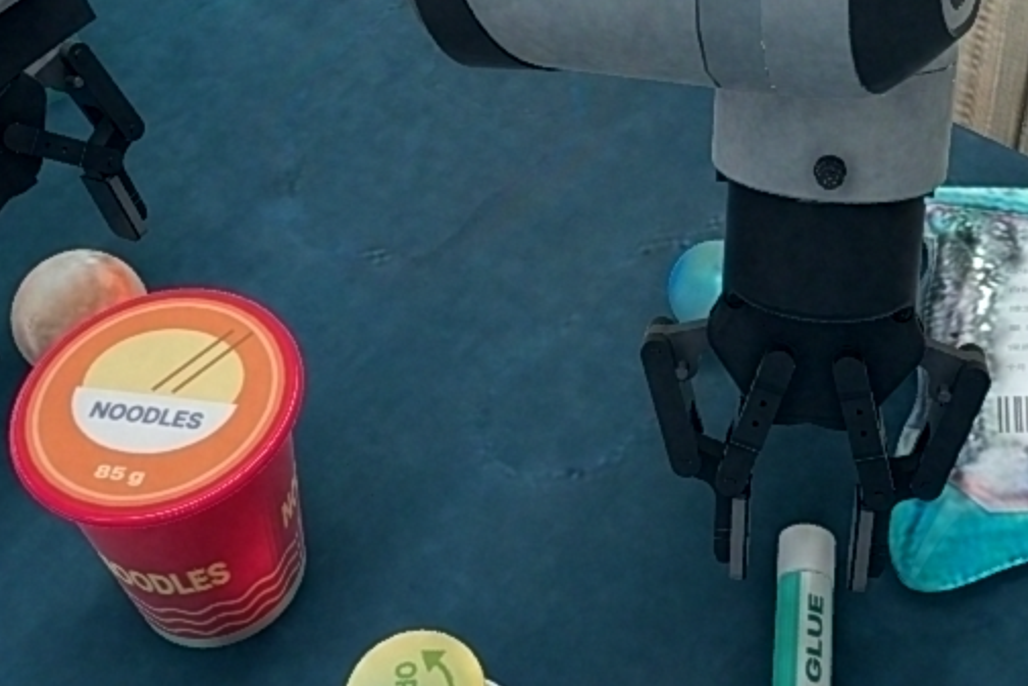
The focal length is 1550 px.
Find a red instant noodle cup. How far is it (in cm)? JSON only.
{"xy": [162, 411], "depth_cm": 59.0}
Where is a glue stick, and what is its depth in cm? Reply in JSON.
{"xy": [796, 617], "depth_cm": 63.2}
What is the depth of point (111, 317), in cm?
62.5
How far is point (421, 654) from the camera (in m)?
0.422
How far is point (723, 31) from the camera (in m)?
0.449
